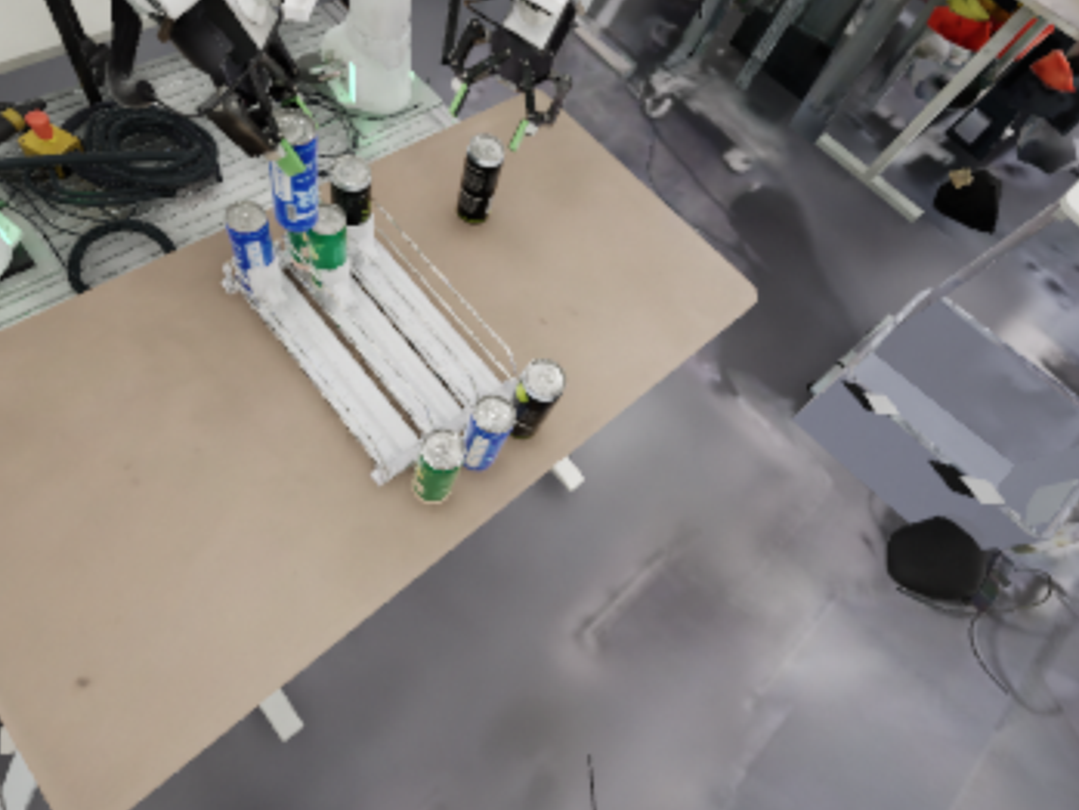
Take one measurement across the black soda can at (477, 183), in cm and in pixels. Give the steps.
True size: about 13.3 cm
Endpoints: (468, 221), (491, 133)
Size in pixels = sqrt((491 - 468)^2 + (221 - 133)^2) = 91 px
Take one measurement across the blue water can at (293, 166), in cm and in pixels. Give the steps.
True size: about 13.1 cm
Endpoints: (293, 108), (293, 231)
Size in pixels = 231 - 108 = 123 px
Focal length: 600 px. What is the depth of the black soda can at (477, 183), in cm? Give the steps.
Depth = focal length * true size / size in pixels = 600 * 13.3 / 91 = 87.7 cm
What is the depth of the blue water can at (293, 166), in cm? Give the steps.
Depth = focal length * true size / size in pixels = 600 * 13.1 / 123 = 63.9 cm
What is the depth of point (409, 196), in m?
1.00
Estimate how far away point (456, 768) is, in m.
1.47
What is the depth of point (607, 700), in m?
1.59
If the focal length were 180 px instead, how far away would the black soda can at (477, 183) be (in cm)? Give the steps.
Depth = focal length * true size / size in pixels = 180 * 13.3 / 91 = 26.3 cm
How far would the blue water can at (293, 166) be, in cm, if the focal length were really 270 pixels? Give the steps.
Depth = focal length * true size / size in pixels = 270 * 13.1 / 123 = 28.8 cm
